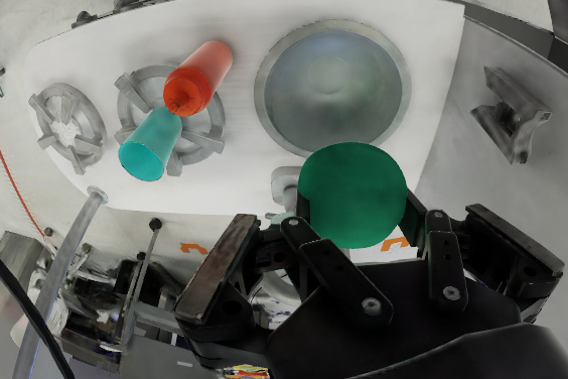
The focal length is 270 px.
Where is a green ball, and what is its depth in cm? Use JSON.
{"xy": [351, 203], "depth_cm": 12.8}
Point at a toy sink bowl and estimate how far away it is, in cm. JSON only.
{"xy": [338, 68], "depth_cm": 31.0}
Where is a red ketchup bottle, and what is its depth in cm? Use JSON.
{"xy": [183, 83], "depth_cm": 15.7}
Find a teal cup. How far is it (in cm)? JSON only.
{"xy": [144, 156], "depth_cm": 24.6}
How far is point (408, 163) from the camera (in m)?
0.329
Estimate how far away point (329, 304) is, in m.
0.073
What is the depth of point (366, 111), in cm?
32.1
